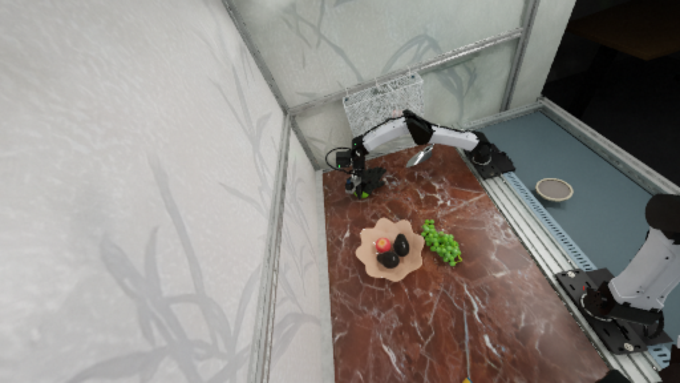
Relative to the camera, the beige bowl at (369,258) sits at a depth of 87 centimetres.
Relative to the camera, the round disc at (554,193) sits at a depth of 83 centimetres.
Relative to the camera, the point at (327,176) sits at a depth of 127 centimetres.
